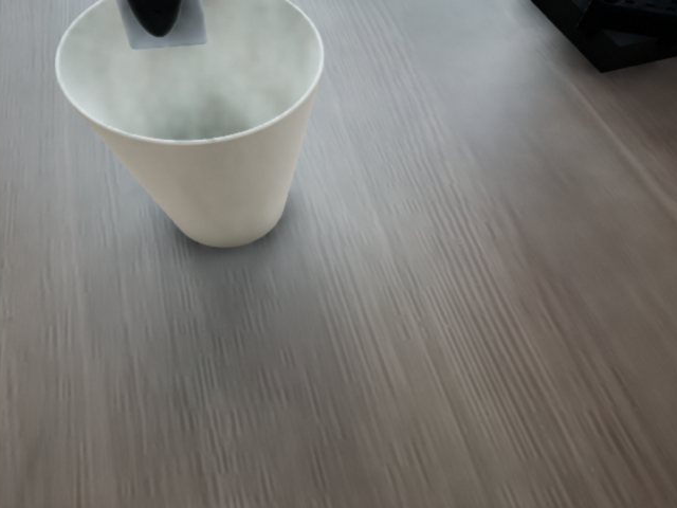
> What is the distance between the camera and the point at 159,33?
About 4.2 inches from the camera.
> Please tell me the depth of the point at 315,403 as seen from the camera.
Roughly 5.8 inches from the viewpoint.
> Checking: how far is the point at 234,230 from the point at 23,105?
~5.1 inches
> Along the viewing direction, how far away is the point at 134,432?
I'd estimate 5.5 inches.
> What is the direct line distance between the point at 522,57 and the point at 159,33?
About 8.4 inches apart.
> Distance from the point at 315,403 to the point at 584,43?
It's about 9.7 inches.
